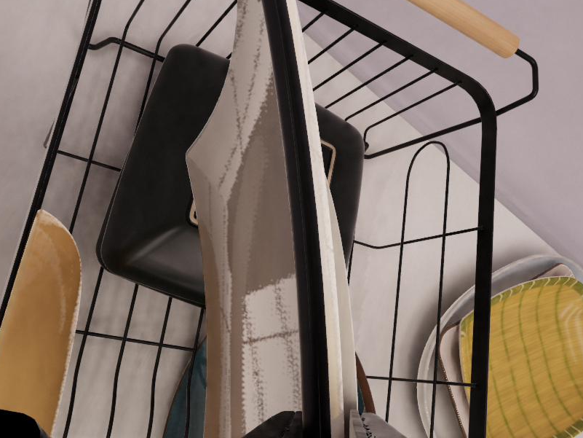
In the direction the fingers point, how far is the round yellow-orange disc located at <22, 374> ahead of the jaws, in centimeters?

7.1 centimeters

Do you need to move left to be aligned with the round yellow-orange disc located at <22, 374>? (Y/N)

Y

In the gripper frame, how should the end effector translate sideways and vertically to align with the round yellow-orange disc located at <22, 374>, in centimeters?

left: 10.6 centimeters, down: 6.6 centimeters

